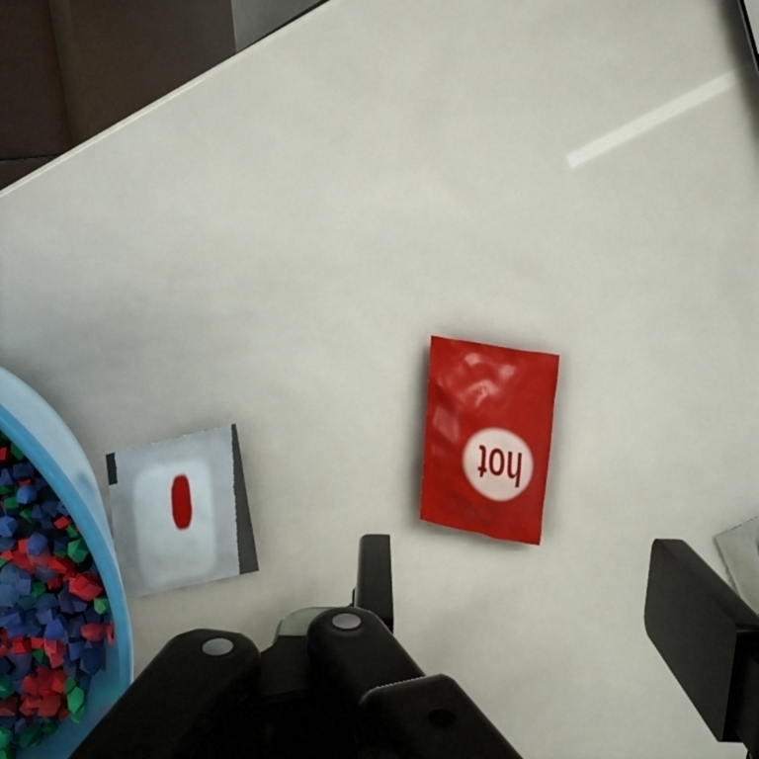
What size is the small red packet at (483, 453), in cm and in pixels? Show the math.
Actual span ≈ 5.9 cm
Edge pixels: (476, 532), (495, 346)
Span in the image = √((495 − 476)² + (532 − 346)²) = 187 px
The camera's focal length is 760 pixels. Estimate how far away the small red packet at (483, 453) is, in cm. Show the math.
Depth = focal length × actual span / span in the image = 760 × 5.9 / 187 = 24.0 cm
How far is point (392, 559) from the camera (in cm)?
24.9
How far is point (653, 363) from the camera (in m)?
0.226
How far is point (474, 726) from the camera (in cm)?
8.4
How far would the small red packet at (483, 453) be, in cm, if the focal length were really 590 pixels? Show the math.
Depth = focal length × actual span / span in the image = 590 × 5.9 / 187 = 18.6 cm
